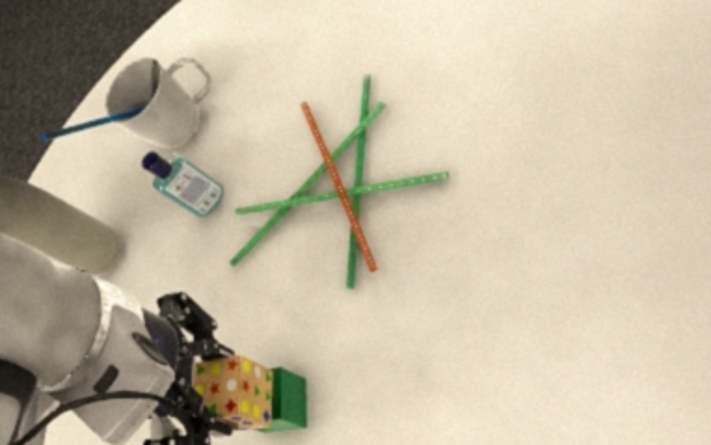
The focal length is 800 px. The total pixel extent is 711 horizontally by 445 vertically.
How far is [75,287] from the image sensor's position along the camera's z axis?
1.735 feet

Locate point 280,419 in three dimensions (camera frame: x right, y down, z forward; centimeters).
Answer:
(-7.1, 18.5, 75.0)

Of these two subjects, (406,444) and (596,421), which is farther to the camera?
(406,444)

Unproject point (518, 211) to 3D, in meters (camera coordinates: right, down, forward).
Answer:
(0.152, -0.011, 0.773)

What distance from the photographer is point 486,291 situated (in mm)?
757

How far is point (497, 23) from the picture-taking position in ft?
2.844

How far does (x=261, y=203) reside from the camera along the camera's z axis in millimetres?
924

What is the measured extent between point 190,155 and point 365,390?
1.336 ft

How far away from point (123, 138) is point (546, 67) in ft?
1.903

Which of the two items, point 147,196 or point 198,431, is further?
point 147,196

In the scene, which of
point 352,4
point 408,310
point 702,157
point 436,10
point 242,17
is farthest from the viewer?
point 242,17

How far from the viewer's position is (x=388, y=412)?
0.755 m

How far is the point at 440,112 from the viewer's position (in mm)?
857

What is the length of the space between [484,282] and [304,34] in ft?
1.370

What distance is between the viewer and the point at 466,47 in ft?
2.866

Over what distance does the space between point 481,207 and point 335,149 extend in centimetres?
18.2

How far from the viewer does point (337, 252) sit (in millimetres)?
849
